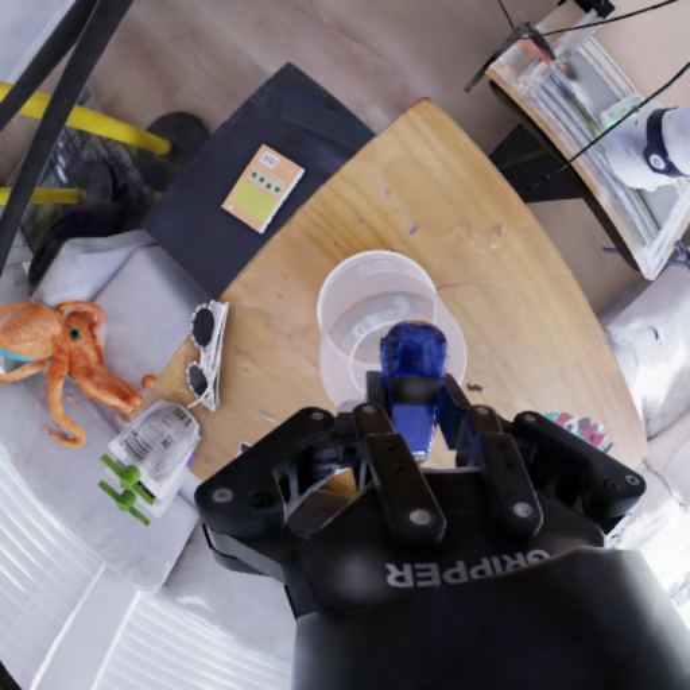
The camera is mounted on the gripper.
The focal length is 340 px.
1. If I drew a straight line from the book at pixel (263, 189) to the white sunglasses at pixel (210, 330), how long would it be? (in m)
0.588 m
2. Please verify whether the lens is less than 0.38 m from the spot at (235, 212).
No
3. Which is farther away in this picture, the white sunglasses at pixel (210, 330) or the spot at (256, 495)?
The white sunglasses at pixel (210, 330)
